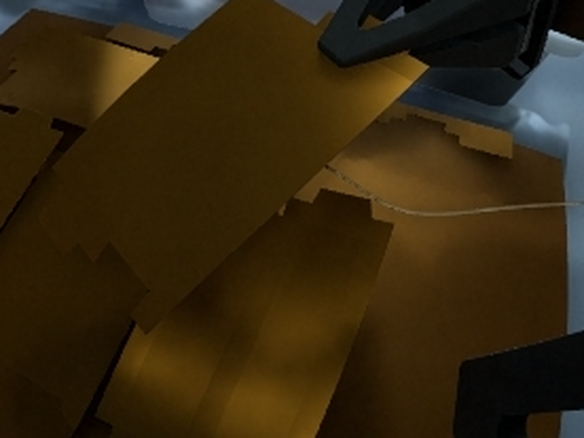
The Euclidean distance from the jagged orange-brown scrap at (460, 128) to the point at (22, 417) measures 29.3 cm.
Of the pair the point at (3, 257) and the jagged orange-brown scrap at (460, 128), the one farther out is the jagged orange-brown scrap at (460, 128).
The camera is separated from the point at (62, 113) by 28.1 cm.
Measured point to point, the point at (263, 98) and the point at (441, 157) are 17.2 cm apart.
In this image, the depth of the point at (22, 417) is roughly 18.7 cm.
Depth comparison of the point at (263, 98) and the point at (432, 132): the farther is the point at (432, 132).
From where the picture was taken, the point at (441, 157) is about 31.8 cm away.
